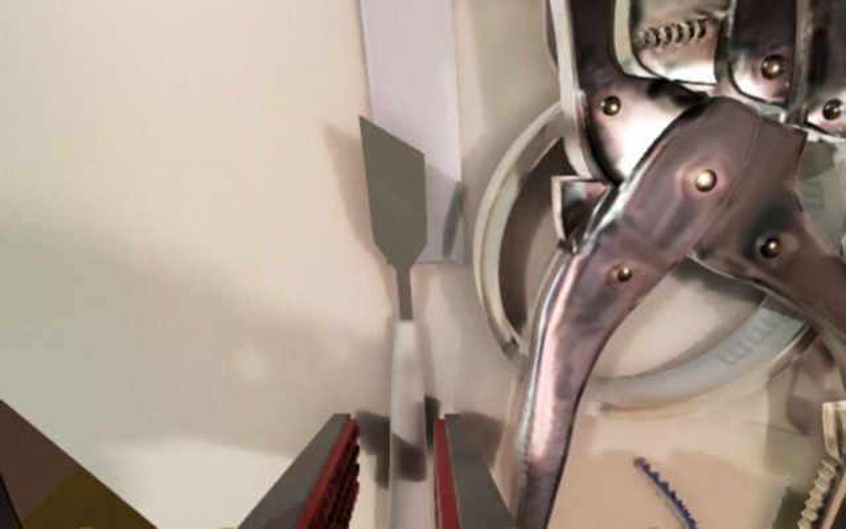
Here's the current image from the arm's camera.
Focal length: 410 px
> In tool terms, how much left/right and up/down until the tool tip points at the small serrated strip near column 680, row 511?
91 millimeters right; 26 millimeters down.
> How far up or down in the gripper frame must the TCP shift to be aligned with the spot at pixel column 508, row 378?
20 millimeters up.
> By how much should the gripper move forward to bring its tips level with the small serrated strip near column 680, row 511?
Approx. 21 millimeters.
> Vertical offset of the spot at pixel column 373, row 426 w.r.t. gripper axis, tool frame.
4 millimeters up.
